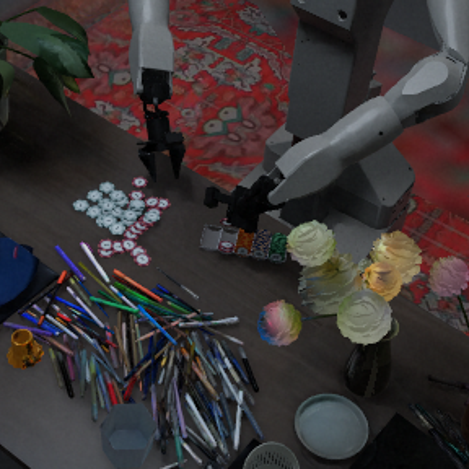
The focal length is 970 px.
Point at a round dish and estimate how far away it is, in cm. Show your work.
Pixel: (316, 429)
Edge pixels: (294, 426), (368, 426)
Span in the image = 368 - 294 = 74 px
Real span ≈ 15.5 cm
Depth = focal length × real span / span in the image = 970 × 15.5 / 74 = 203.2 cm
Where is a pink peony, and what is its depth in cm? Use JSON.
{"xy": [445, 277], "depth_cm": 194.3}
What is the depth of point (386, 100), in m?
2.103
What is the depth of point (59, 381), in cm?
204.4
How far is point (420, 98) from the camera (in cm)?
207.3
